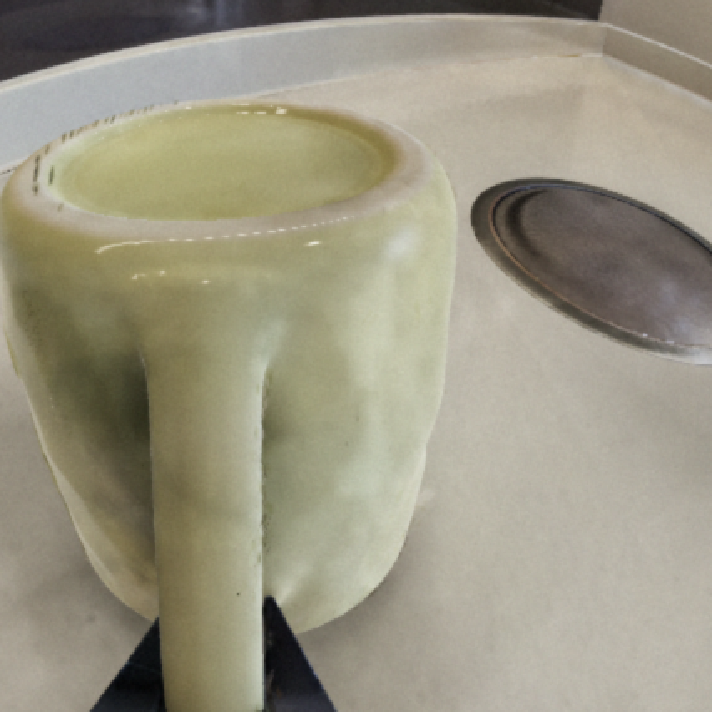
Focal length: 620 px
> Which sits closer to the camera, the light green mug at 281,440 or the surface at 677,194, in this frame?
Between the light green mug at 281,440 and the surface at 677,194, the one that comes first in depth is the light green mug at 281,440.
> What depth does the camera see the surface at 193,336 at?
The distance from the camera to the surface at 193,336 is 7.1 centimetres.
> If you measured straight from the light green mug at 281,440 to the surface at 383,351 with a ruler, what would you get?
Going straight from the light green mug at 281,440 to the surface at 383,351 covers 1.9 centimetres.
> Note to self: check how much farther the surface at 605,330 is from the camera than the surface at 258,167.
The front-to-back separation from the surface at 258,167 back to the surface at 605,330 is 15.2 centimetres.
> what's the real distance the surface at 677,194 to the surface at 176,72
Measured point to point, the surface at 677,194 and the surface at 176,72 are 36.0 centimetres apart.
> How far is the surface at 176,72 from me, looking through this camera?
From the viewpoint of this photo, the surface at 176,72 is 38.0 centimetres away.
> Tell me the distance from the camera to the surface at 159,370.
The camera's distance to the surface at 159,370 comes out to 7.2 centimetres.
> Based on this photo, what's the distance between the surface at 159,370 and the surface at 605,330?
A straight line from the surface at 159,370 to the surface at 605,330 would be 22.2 centimetres long.
